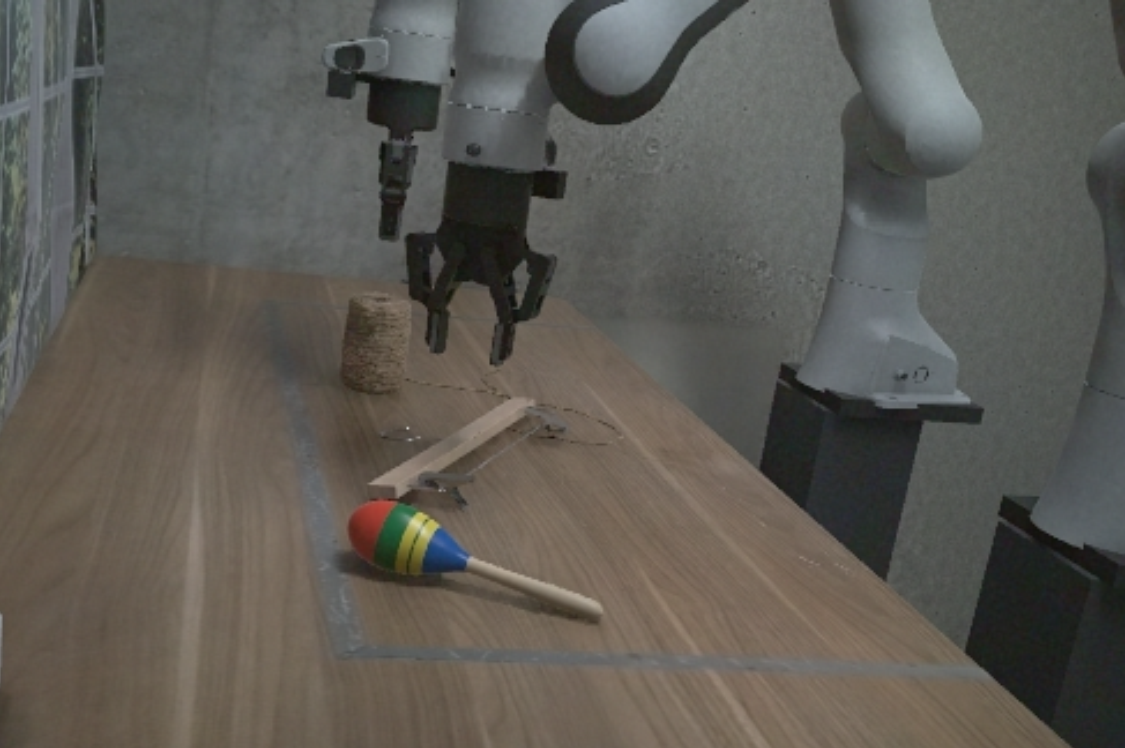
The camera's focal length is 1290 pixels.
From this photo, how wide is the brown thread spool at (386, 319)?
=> It measures about 6.7 cm.
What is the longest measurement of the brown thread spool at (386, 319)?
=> It's 11.2 cm long.
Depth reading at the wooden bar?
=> Looks like 119.0 cm.
